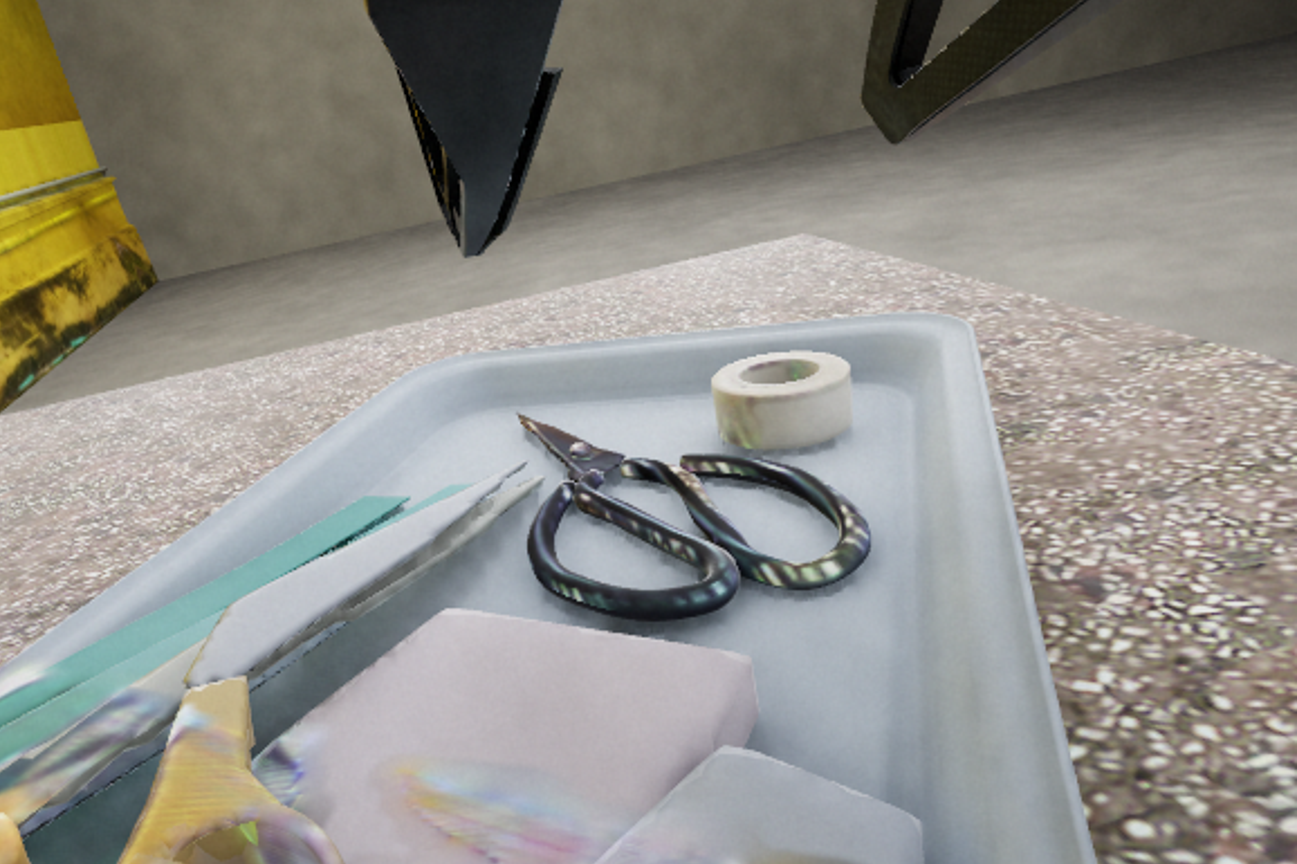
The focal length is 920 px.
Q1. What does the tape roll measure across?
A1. 4.1 cm

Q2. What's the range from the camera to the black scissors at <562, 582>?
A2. 21.6 cm

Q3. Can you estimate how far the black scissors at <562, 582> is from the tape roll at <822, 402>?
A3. 10.4 cm

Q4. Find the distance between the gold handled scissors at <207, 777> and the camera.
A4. 13.3 cm

